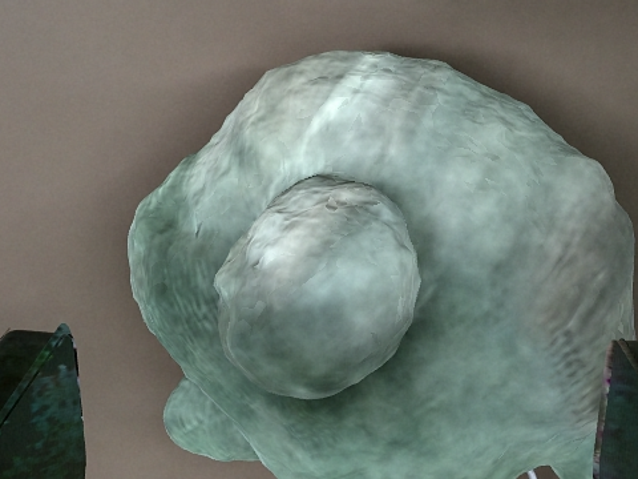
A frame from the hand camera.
The offset in depth of the surface at (44, 111) relative to the surface at (275, 109) is 3.9 centimeters.
The distance from the camera to the surface at (596, 136) is 18.3 centimeters.
The surface at (594, 474) lies at roughly 10.6 centimeters from the camera.
